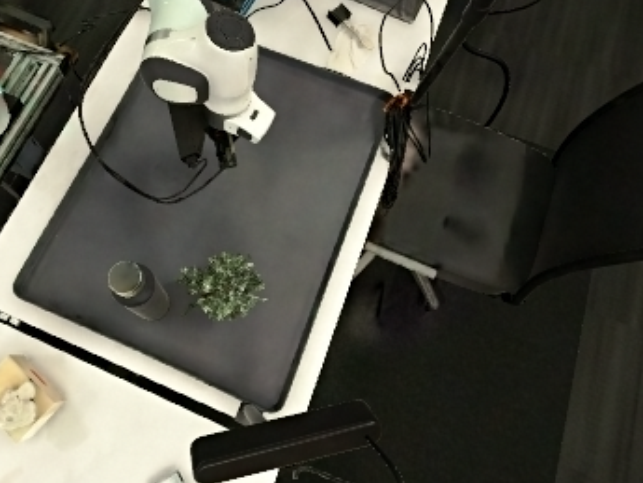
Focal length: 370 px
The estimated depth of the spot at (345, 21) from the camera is 106.4 centimetres.
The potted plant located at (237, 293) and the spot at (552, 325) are 153.6 centimetres apart.
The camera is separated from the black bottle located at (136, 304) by 50.4 centimetres.
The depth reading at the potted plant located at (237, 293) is 67.1 centimetres.
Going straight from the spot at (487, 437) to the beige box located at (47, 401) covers 154.0 centimetres.
